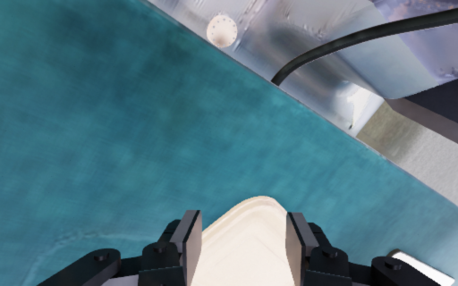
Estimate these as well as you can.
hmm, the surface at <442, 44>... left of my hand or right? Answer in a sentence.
The lateral correction needed for the surface at <442, 44> is to the right.
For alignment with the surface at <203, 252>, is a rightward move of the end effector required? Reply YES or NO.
NO
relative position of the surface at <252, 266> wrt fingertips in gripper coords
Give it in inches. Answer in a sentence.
To bring the fingertips to the surface at <252, 266>, the gripper must move 0.4 in to the right, 3.9 in down and 5.6 in forward.
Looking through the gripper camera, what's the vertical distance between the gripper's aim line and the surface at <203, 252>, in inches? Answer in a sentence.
In the tool frame, the surface at <203, 252>'s up/down displacement from the approach line is 2.8 in down.
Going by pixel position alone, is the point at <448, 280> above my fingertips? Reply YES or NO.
NO.
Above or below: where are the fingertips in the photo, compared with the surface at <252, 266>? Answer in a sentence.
In the photo, the fingertips are above the surface at <252, 266>.
